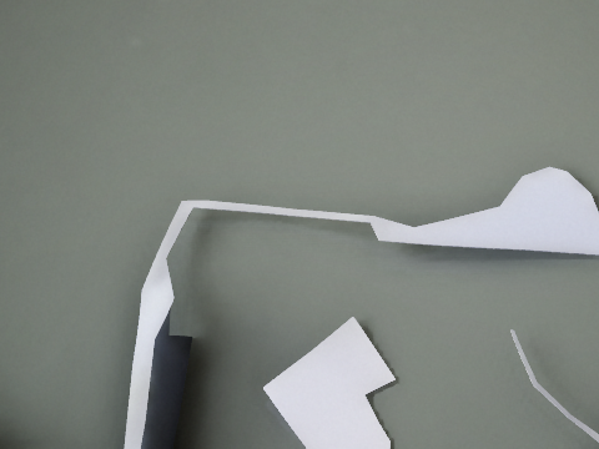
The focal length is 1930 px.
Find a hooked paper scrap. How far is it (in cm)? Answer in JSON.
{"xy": [325, 418], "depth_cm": 34.6}
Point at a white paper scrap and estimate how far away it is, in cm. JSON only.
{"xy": [548, 202], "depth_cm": 36.9}
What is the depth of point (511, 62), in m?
0.389
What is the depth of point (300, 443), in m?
0.345
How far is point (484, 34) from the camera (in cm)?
39.3
